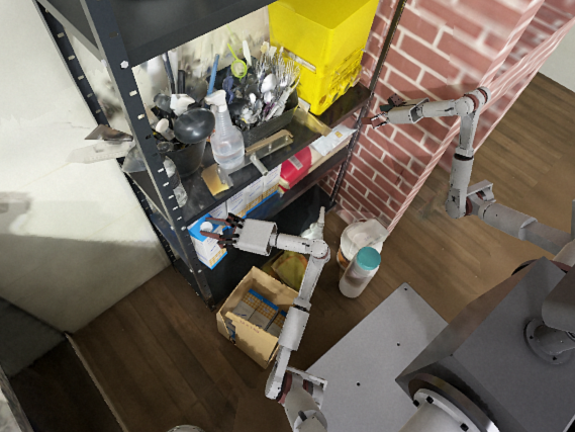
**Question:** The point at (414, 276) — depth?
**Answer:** 1.80 m

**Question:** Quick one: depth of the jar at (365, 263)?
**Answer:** 1.45 m

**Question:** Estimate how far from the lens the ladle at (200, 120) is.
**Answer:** 0.80 m

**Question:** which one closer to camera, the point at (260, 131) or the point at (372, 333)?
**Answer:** the point at (260, 131)

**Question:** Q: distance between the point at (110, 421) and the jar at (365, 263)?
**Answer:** 1.05 m

